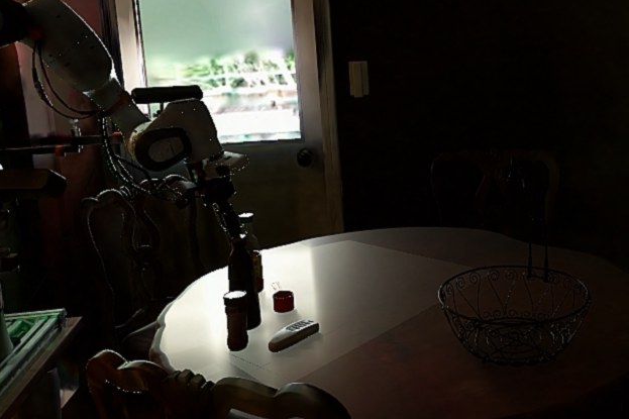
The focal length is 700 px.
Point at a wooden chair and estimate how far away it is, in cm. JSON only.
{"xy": [490, 159], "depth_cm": 264.5}
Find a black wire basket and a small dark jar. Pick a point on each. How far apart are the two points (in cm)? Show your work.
Black wire basket: pixel (586, 311), depth ≈ 132.3 cm
Small dark jar: pixel (239, 313), depth ≈ 145.1 cm
Offset across the image ≈ 68.5 cm
Depth offset = 145.1 - 132.3 = 12.8 cm
Total distance = √(offset across the image² + depth offset²) = √(68.5² + 12.8²) = 69.7 cm
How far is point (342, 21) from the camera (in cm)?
270.5
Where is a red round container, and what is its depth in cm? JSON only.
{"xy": [287, 300], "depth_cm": 164.6}
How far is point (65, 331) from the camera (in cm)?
158.4
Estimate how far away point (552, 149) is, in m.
2.797
